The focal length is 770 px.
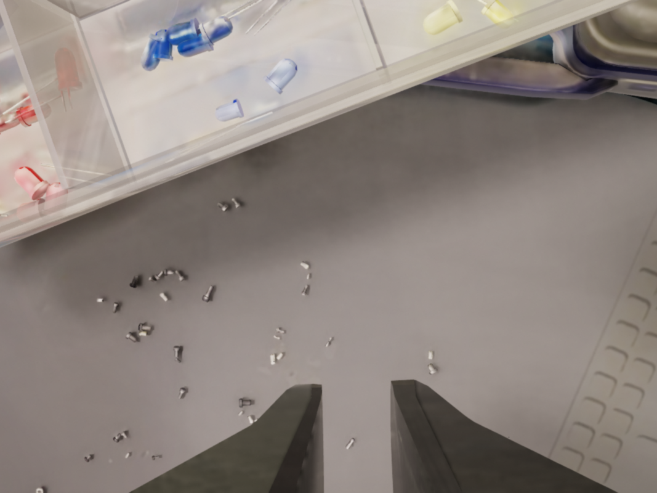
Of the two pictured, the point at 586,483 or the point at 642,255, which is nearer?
the point at 586,483

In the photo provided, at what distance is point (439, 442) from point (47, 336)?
21.4 centimetres

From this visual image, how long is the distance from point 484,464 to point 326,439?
185 millimetres

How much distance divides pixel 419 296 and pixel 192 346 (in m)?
0.08

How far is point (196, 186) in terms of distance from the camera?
268 millimetres

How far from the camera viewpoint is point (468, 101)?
25.1 centimetres

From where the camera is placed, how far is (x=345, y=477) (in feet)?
0.88

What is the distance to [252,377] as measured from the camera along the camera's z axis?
27.1 cm

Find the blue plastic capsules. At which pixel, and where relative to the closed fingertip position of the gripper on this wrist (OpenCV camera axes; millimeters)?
(191, 40), offset (-38, -85, 47)

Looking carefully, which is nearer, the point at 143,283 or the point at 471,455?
the point at 471,455

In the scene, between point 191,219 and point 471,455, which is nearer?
point 471,455

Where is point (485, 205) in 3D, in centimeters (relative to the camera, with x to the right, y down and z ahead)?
(5.2, -1.3, 25.4)

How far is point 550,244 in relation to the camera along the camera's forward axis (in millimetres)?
251

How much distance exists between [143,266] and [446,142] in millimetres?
113

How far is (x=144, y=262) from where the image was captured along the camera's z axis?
27.3 cm

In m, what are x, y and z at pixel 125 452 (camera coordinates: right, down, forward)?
(-0.073, 0.074, 0.280)

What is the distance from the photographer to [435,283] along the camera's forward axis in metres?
0.26

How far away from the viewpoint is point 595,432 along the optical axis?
0.835 ft
